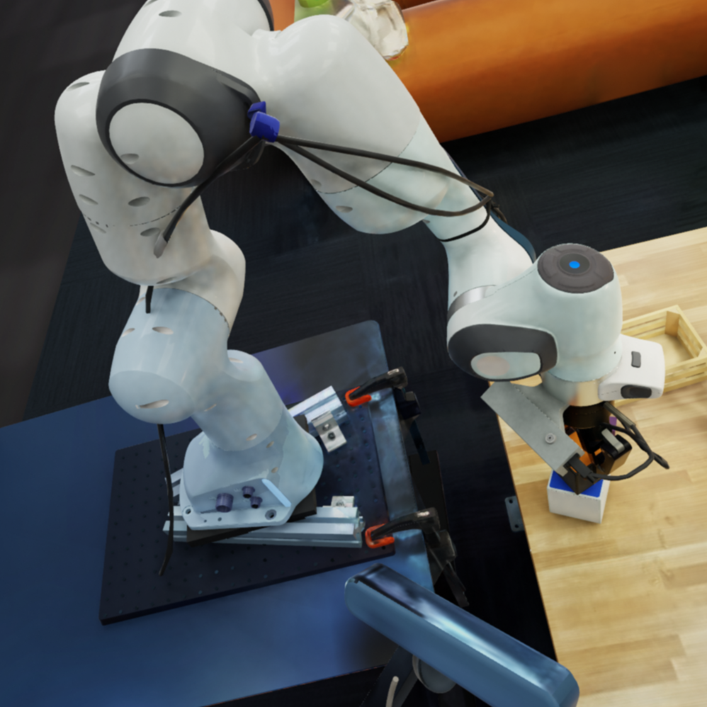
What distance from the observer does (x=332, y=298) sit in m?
2.467

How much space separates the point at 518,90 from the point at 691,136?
2.108ft

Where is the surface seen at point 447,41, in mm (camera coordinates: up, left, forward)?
(1043, -316, 2431)

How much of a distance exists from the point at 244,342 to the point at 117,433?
1.149 metres

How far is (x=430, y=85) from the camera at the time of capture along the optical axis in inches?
94.83

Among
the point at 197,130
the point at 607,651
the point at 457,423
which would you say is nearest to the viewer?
the point at 197,130

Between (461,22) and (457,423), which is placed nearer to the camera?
(457,423)

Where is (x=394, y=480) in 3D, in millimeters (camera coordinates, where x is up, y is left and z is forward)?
(-192, -62, 1093)

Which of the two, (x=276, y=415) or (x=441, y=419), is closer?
(x=276, y=415)

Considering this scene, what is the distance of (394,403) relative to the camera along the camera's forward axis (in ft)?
3.885

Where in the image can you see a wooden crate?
(676,341)

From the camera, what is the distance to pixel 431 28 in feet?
8.172

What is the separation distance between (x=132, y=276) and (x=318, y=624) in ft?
1.803

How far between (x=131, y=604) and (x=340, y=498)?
34.3 cm

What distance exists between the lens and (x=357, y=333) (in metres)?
1.304

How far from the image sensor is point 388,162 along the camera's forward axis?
573 mm

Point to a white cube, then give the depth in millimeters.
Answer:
[560, 495], 975 millimeters

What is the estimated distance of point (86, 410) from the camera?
4.499 ft

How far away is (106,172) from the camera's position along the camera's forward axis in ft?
2.003
